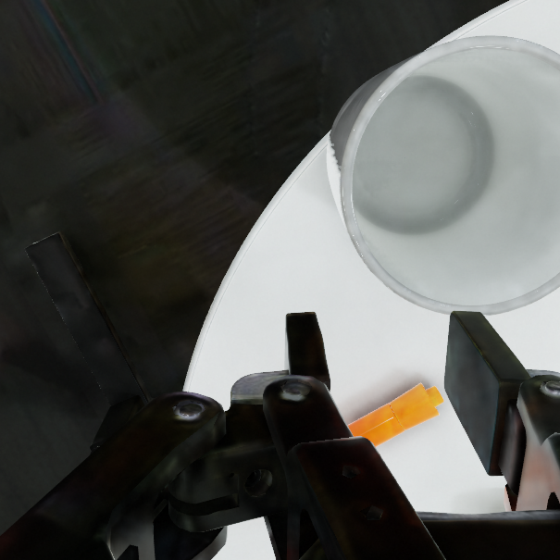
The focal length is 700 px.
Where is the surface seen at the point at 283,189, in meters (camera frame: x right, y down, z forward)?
(0.002, -0.045, 0.350)

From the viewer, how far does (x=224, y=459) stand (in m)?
0.117

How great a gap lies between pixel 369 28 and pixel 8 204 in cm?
61.4

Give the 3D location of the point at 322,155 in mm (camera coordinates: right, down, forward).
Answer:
(21, -61, 345)

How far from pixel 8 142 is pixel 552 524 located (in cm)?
110.1

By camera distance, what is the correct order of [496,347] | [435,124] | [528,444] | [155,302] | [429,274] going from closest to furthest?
1. [528,444]
2. [496,347]
3. [429,274]
4. [435,124]
5. [155,302]

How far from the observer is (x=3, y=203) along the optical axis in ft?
3.585

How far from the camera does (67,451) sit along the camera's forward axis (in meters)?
1.197

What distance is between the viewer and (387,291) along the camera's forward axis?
0.363 m

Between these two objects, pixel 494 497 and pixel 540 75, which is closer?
pixel 540 75

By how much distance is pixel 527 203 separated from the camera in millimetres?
288

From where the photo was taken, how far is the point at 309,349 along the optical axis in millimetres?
147

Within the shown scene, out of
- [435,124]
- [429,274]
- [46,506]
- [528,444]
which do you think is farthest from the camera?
[435,124]

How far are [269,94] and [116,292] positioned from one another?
396mm

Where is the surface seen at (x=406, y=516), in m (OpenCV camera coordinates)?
(0.016, 0.029, 0.087)

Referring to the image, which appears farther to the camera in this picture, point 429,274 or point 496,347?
point 429,274

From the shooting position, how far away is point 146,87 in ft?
3.461

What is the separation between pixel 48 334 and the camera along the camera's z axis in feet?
3.760

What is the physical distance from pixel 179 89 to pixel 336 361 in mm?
781

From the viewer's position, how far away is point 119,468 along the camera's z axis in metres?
0.102

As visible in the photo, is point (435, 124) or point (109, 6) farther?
point (109, 6)

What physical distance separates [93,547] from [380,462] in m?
0.039

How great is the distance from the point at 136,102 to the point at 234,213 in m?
0.224
